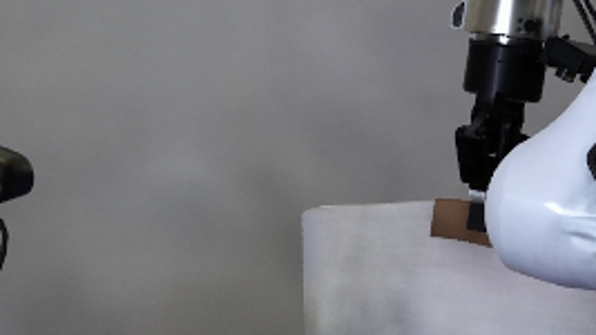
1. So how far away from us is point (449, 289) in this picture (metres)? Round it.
Around 2.7 meters.
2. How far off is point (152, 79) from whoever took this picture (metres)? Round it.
Depth: 3.1 meters.
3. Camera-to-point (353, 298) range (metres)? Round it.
Its depth is about 2.7 meters.
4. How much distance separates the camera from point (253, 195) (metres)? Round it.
Estimated at 3.2 meters.
